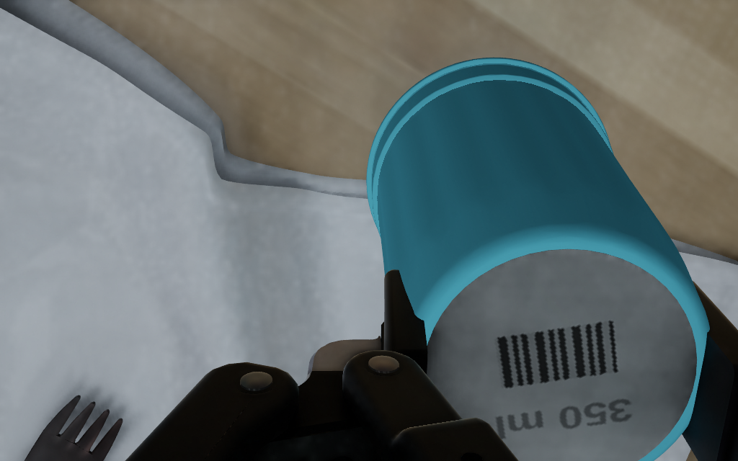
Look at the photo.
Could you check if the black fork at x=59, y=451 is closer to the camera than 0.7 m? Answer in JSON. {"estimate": true}
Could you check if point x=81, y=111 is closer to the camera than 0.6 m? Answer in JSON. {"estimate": true}
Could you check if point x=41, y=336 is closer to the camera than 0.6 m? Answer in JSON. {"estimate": true}
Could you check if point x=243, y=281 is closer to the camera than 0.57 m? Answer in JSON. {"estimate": true}
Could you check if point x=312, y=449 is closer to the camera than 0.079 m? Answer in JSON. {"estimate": false}
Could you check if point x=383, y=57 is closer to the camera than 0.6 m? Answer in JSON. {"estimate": true}
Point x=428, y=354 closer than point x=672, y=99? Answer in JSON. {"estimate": true}
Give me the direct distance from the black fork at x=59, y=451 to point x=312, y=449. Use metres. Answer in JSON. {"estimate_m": 0.234}
